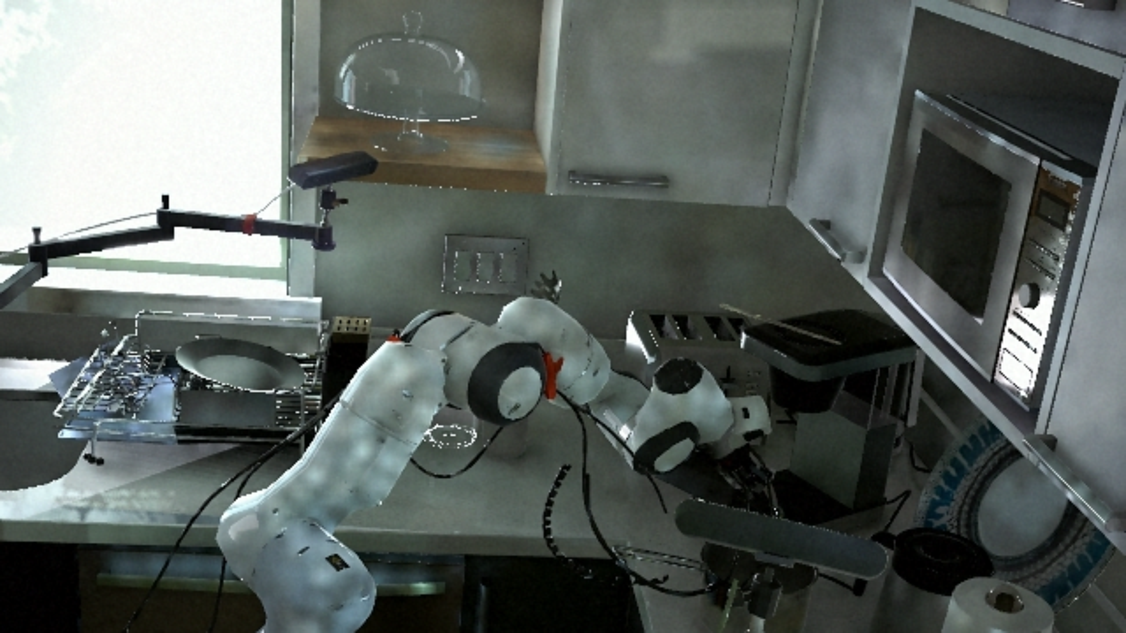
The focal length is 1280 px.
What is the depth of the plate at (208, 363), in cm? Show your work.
Physical span: about 23.0 cm
Opposite edges: (174, 355), (305, 374)
Span in the image = sqrt((305 - 174)^2 + (374 - 355)^2) = 132 px
Depth = focal length * physical span / span in the image = 1280 * 23.0 / 132 = 223.0 cm
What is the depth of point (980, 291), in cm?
149.1
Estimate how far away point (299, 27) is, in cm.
238.6
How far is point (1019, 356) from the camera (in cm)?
139.9
